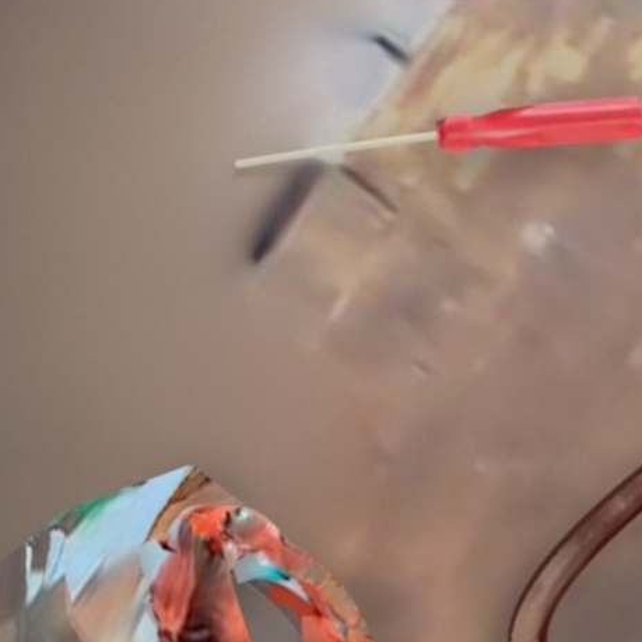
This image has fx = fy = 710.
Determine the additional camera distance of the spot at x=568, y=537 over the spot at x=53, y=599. 6.4 centimeters
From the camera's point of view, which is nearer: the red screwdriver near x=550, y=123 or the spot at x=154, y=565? the spot at x=154, y=565
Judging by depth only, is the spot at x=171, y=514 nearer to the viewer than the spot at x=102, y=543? nope
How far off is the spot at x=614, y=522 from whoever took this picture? 20.8 centimeters
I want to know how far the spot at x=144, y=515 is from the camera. 19.6 centimeters
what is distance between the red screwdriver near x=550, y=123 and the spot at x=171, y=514 17.2 centimeters
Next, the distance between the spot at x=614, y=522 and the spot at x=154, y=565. 14.1 centimeters
